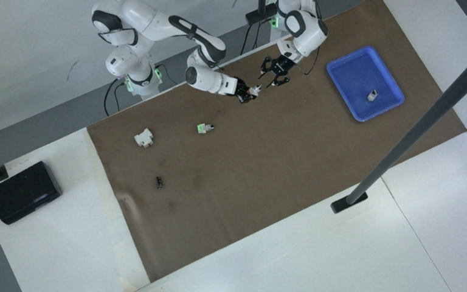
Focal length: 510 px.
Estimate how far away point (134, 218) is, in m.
2.29
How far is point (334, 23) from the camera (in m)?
2.54
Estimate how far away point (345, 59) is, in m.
2.46
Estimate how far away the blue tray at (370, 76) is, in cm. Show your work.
Real span ≈ 33.3 cm
Opposite edges: (348, 54), (383, 112)
Apparent span = √((383 - 348)² + (112 - 54)²) = 68 px
Depth = focal length · real span / apparent span = 510 · 33.3 / 68 = 249.8 cm
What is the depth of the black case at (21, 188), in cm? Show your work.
Real span ≈ 18.9 cm
Opposite edges: (14, 175), (34, 211)
Apparent span = √((34 - 14)² + (211 - 175)²) = 41 px
Depth = focal length · real span / apparent span = 510 · 18.9 / 41 = 235.1 cm
